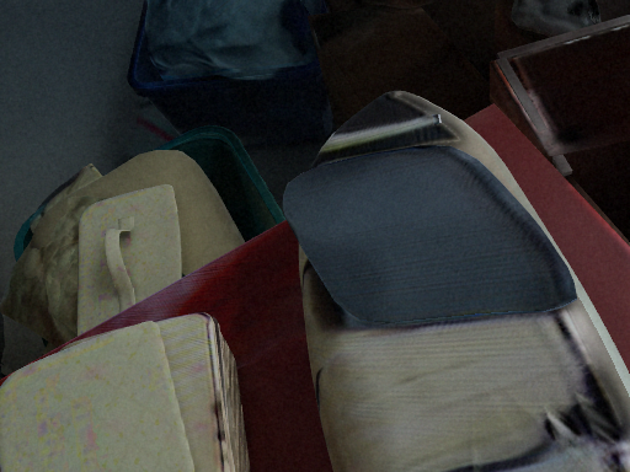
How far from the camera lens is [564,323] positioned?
58.2cm

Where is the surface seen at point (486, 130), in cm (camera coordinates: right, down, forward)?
(21.1, -12.9, 89.9)

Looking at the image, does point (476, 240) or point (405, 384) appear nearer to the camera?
point (405, 384)

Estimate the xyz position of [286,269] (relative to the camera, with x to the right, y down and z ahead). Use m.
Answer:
(-0.034, 0.039, 0.850)

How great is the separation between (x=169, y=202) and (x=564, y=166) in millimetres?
621

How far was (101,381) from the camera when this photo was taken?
26.49 inches

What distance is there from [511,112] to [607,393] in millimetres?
691

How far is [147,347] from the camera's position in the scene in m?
0.683

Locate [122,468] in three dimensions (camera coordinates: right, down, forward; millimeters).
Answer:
(-165, 200, 627)

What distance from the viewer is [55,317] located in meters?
1.200

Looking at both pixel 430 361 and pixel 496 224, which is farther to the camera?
pixel 496 224

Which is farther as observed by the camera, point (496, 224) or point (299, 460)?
point (299, 460)

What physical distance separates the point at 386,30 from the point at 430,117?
770 mm

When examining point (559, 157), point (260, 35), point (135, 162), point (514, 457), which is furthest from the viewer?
point (260, 35)

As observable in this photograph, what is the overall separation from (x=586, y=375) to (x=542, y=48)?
0.746 m

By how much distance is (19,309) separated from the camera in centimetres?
128.4

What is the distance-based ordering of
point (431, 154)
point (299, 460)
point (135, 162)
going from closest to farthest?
point (431, 154)
point (299, 460)
point (135, 162)

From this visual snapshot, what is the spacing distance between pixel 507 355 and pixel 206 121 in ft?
4.649

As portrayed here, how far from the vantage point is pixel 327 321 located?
629 millimetres

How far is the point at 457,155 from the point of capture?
66.7 cm

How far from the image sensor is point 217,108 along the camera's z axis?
5.956 feet

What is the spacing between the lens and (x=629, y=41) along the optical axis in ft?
3.758

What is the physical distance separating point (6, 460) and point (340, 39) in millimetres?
995
